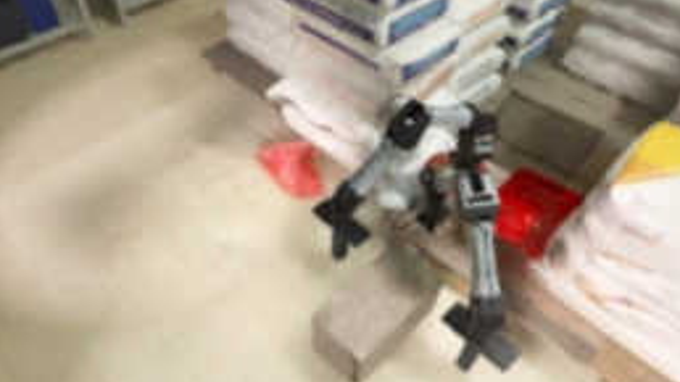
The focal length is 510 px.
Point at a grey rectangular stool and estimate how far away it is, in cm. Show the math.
Pixel: (336, 330)
Edge pixels: (326, 358), (424, 260)
Size in pixels = √((424 - 326)² + (358 - 260)²) = 139 px
True size ≈ 42.1 cm
Depth = focal length · true size / size in pixels = 510 · 42.1 / 139 = 154.5 cm
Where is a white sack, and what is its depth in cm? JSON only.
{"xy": [372, 67], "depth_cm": 165.1}
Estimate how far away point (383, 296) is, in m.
1.508
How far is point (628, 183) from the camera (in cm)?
123.2
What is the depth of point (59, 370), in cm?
157.5
